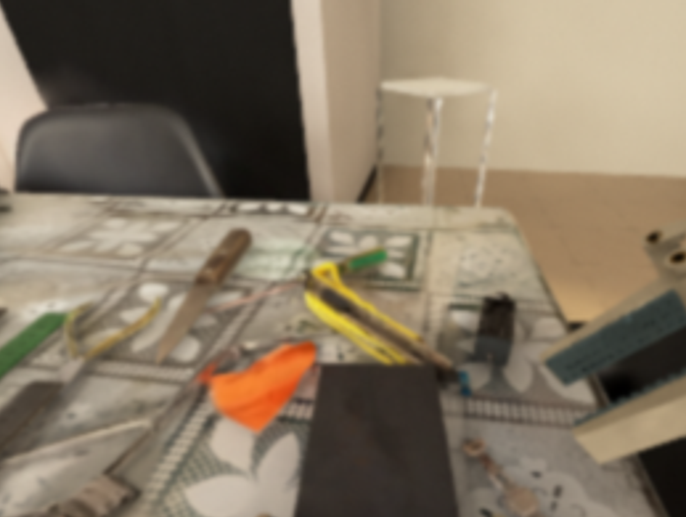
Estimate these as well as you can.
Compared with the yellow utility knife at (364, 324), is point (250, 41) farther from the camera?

Yes.

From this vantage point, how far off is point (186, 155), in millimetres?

829 millimetres.

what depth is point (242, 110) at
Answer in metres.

1.960 metres.

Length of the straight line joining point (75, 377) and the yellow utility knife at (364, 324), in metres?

0.195 metres.

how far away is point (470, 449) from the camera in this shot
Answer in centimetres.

19.8 centimetres.

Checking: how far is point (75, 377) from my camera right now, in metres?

0.274 metres.

